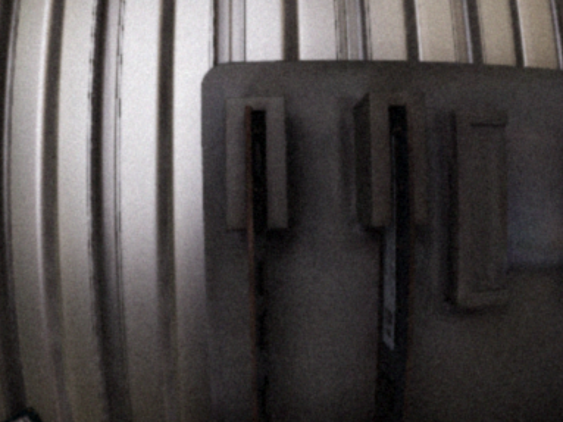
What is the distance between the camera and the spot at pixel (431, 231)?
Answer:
around 5.7 inches
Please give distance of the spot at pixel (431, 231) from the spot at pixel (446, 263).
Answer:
around 0.4 inches
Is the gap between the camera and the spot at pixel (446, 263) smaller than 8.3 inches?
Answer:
yep
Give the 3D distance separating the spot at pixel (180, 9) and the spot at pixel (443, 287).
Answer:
around 4.8 inches
